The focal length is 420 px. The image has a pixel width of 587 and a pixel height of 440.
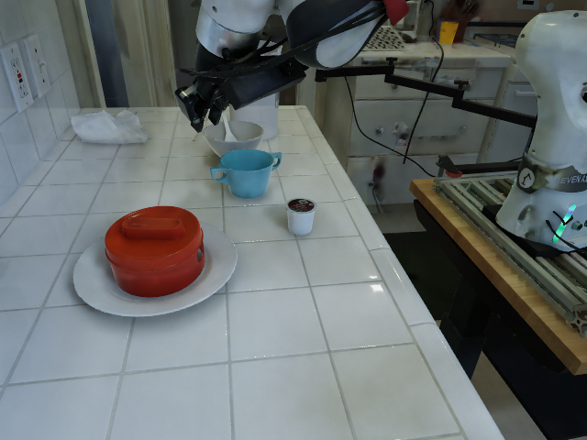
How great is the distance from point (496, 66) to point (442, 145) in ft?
1.494

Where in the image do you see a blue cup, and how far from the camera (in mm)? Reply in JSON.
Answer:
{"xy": [249, 165], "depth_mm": 808}

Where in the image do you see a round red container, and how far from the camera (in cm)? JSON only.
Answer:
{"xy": [148, 262], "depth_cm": 49.6}

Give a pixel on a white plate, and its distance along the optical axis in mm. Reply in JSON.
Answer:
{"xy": [105, 294], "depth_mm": 515}

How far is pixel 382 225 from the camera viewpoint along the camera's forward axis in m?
2.449

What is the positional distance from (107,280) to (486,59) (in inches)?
83.00

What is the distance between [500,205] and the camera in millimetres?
918

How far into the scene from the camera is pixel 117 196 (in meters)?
0.756

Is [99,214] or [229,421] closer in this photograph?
[229,421]

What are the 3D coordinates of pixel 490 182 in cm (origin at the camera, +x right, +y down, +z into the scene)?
(49.6, -9.4, 106.4)

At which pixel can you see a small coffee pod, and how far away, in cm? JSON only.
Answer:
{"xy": [304, 208], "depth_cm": 65.4}

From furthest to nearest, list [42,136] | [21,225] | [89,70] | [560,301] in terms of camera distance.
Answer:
[89,70] → [42,136] → [560,301] → [21,225]

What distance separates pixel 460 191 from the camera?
1000 millimetres

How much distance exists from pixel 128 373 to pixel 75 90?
92.7 cm

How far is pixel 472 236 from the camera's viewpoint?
0.906 metres

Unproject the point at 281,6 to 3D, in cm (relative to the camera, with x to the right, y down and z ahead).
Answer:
(-1.6, -26.9, 53.2)

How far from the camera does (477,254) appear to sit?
0.862m

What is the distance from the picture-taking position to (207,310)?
1.723ft

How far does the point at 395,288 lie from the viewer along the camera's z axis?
57.2cm

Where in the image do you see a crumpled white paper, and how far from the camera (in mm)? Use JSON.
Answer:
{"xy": [104, 125], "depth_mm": 931}

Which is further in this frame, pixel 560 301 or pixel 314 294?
pixel 560 301

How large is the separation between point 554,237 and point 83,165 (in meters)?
0.928
